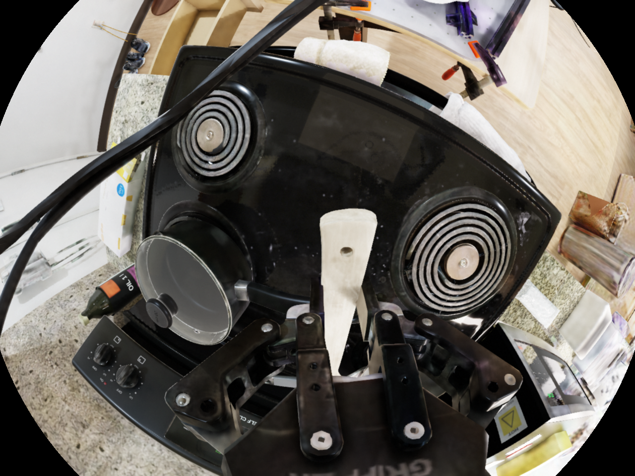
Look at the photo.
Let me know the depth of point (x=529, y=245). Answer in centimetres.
Depth: 29 cm.
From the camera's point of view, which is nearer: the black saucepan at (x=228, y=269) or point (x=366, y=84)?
Point (x=366, y=84).
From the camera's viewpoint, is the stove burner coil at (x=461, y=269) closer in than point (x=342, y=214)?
no
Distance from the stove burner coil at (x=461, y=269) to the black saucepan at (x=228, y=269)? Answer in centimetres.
roughly 36 cm
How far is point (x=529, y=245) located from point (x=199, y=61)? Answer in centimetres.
Roughly 66 cm in a straight line.
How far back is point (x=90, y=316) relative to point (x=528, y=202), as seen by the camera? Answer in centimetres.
by 6 cm
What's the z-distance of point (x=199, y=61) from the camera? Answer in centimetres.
Close to 28 cm.
